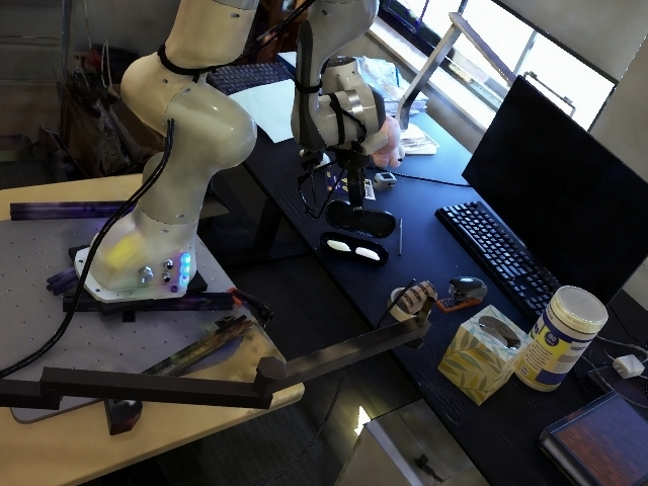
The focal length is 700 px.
Operator: Give the depth of the black keyboard at <521, 276> relative to the camera.
A. 2.40 meters
B. 1.71 meters
Robot: B
Operator: Give the depth of the black rounded shell at <381, 227> relative to the camera.
A. 0.46 meters
B. 0.88 meters
C. 1.68 meters
Robot: C
Operator: Give the depth of the tissue box at <482, 355> relative to the camera.
A. 1.93 meters
B. 4.00 meters
C. 1.34 meters
D. 2.77 meters
Robot: C
Operator: Give the depth of the desk lamp at <469, 32> relative to the camera.
A. 3.55 meters
B. 1.91 meters
Robot: B
Operator: Give the depth of the wipes canister at <569, 306> relative to the camera.
A. 1.36 meters
B. 0.34 meters
C. 0.68 meters
D. 0.17 meters
Robot: A
Operator: Give the depth of pixel <460, 84> relative to the camera.
A. 1.51 meters
B. 2.54 meters
Robot: B
Operator: Would you say pixel <39, 217> sits under 2 meters away from the camera?
A. No
B. Yes
Robot: B
Operator: Relative to the camera, is pixel <553, 313> nearer than pixel <473, 138>?
A. No
B. Yes
Robot: B
